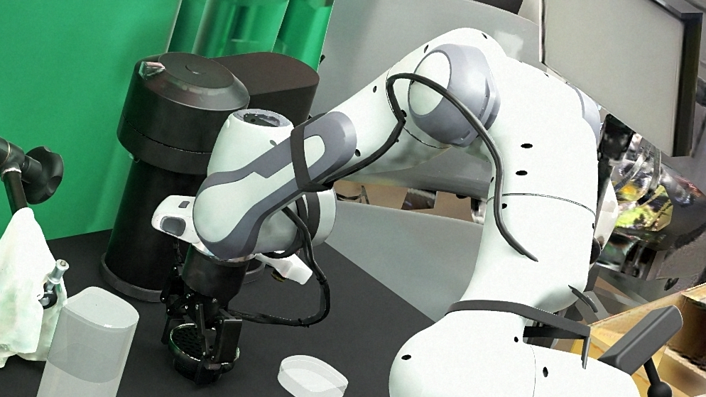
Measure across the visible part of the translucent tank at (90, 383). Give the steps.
Actual span ≈ 8.3 cm
Endpoints: (44, 369), (117, 391)
Span in pixels = √((117 - 44)² + (391 - 369)²) = 76 px
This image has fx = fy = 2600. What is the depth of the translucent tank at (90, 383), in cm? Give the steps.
Distance from the camera = focal length × actual span / span in pixels = 2600 × 8.3 / 76 = 283.9 cm
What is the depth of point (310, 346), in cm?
334.9
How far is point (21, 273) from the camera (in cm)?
297.9
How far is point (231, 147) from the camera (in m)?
3.036
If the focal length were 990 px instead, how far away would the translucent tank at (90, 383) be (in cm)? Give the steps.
Distance from the camera = focal length × actual span / span in pixels = 990 × 8.3 / 76 = 108.1 cm
